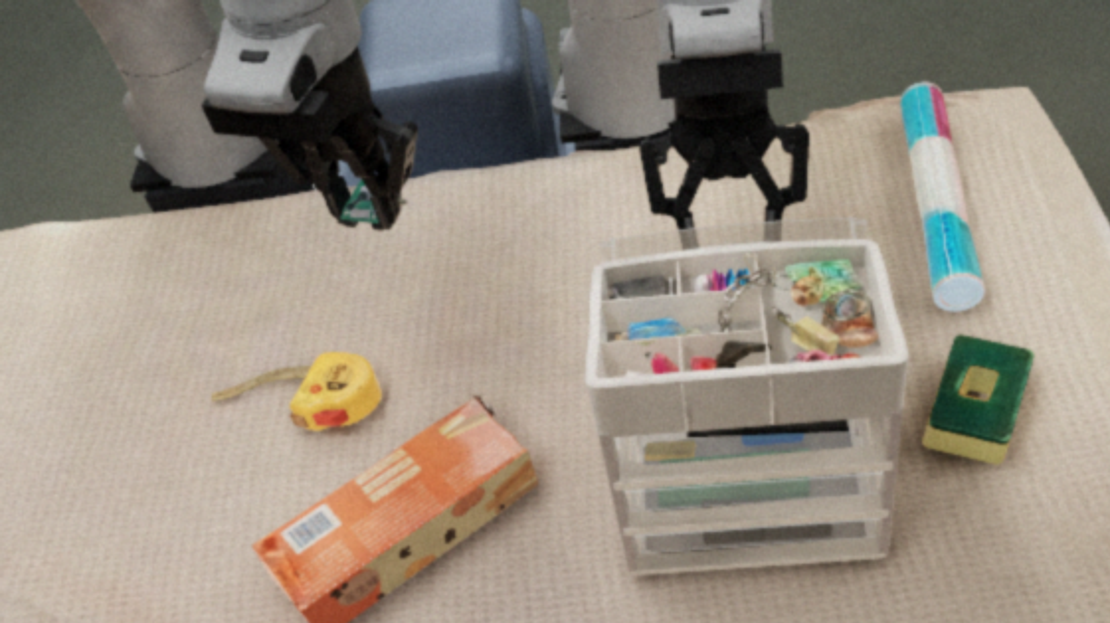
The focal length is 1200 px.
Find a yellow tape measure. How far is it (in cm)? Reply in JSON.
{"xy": [323, 402], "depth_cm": 108.9}
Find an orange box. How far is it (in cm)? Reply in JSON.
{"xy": [426, 509], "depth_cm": 97.9}
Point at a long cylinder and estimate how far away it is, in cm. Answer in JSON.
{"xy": [928, 155], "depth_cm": 120.1}
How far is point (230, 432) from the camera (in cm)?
112.8
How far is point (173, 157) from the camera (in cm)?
134.9
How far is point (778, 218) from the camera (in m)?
0.982
